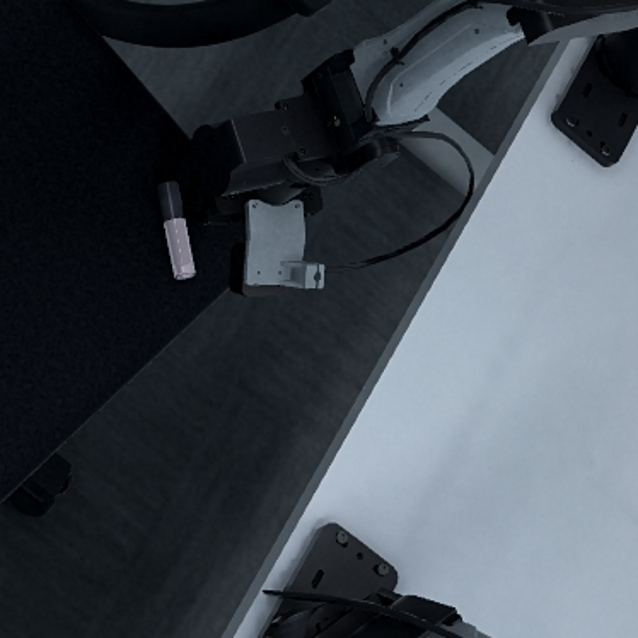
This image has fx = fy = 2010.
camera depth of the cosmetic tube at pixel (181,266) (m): 1.80
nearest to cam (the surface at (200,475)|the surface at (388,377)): surface at (388,377)
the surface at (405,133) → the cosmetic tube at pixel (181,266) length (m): 0.35
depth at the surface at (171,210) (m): 1.81
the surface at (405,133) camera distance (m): 1.52
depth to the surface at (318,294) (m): 2.47
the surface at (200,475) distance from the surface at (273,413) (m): 0.13
